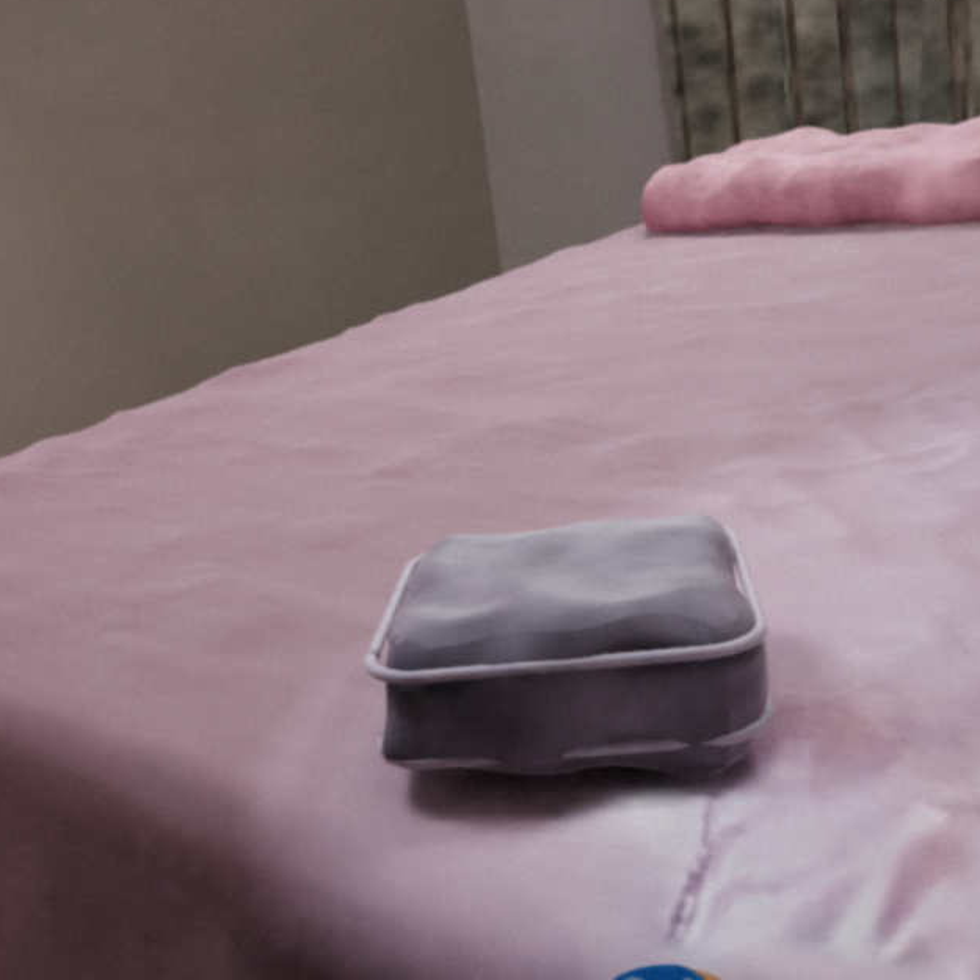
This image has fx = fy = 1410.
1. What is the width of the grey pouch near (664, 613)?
roughly 6.7 inches
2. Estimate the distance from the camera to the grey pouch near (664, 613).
roughly 23.6 inches
